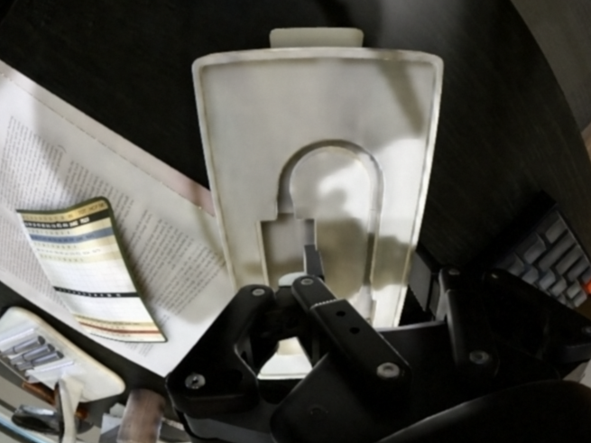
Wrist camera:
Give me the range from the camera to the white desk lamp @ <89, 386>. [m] 0.334 m
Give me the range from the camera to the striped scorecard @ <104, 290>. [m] 0.228 m
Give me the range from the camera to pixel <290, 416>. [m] 0.067 m
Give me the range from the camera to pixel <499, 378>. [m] 0.068 m
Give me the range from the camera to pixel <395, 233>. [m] 0.150 m
